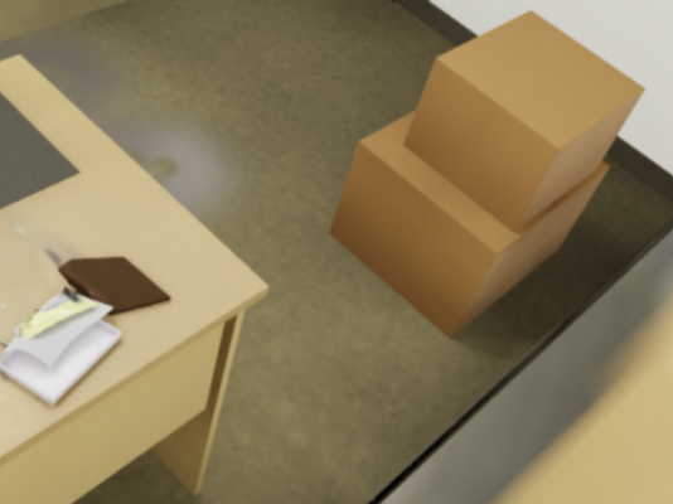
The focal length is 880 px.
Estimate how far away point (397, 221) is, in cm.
248.2
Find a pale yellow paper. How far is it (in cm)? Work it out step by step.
Pixel: (62, 313)
Opposite edges: (16, 335), (87, 299)
Apparent size = √((87 − 16)² + (335 − 299)²) = 80 px
Physical size ≈ 11.9 cm
Depth = focal length × physical size / apparent size = 880 × 11.9 / 80 = 130.9 cm
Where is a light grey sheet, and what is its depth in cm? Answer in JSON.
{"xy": [62, 334], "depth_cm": 132.4}
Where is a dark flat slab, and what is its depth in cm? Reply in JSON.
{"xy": [92, 274], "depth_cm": 143.4}
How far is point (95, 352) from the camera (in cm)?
134.7
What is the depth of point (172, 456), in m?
2.051
